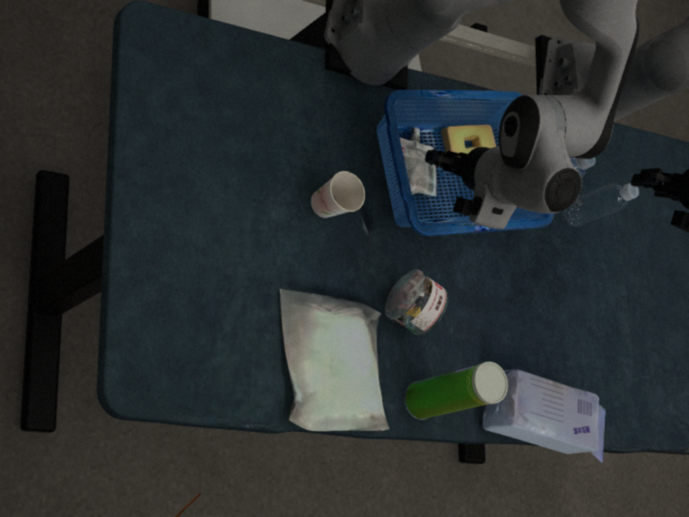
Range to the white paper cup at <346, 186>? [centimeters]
219

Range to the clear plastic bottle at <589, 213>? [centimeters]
246

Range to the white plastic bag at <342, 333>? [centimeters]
212

